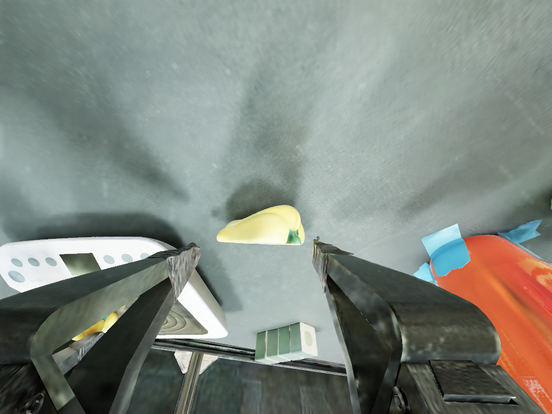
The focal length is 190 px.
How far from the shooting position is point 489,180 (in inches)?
4.90

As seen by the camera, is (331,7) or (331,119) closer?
(331,7)

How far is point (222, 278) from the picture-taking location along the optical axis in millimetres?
213

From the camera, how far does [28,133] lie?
0.11 m

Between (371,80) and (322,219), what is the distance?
9.2 cm

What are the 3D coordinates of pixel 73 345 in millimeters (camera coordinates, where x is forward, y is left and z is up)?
(145, 152, -104)

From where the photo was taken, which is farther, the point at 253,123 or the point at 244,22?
the point at 253,123

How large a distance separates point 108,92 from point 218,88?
0.06 metres

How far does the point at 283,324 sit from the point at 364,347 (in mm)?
268

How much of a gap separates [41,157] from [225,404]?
0.45m

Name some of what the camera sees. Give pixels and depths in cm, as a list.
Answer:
- green block (303, 335): 28.4 cm
- yellow bell pepper (287, 222): 11.6 cm

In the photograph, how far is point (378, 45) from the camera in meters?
0.08

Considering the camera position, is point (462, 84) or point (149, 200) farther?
point (149, 200)

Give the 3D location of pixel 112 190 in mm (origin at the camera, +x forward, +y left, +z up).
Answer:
(135, 115, 12)

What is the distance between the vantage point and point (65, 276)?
0.15 meters

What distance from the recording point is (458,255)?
6.00 inches

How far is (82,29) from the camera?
8.0cm

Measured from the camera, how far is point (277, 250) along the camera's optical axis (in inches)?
7.01
